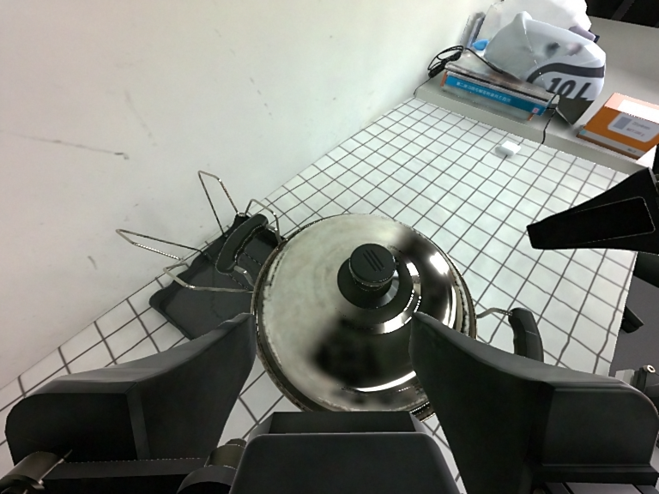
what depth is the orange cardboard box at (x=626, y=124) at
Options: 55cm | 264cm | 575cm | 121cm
55cm
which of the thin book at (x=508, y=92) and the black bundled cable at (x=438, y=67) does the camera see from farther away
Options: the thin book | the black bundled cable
the black bundled cable
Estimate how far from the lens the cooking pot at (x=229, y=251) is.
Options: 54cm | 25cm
25cm
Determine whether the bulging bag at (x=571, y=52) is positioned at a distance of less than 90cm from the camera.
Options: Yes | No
Yes
